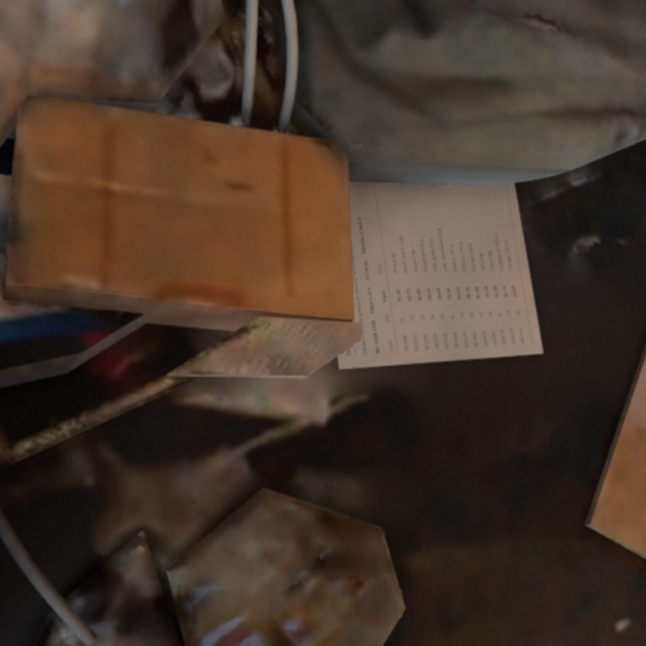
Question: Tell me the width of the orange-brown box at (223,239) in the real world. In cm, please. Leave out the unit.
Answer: 10.0

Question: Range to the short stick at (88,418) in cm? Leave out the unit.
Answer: 34.7

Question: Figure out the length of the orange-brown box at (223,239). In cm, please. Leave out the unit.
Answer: 16.1

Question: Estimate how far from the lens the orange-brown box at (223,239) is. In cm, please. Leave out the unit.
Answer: 38.2

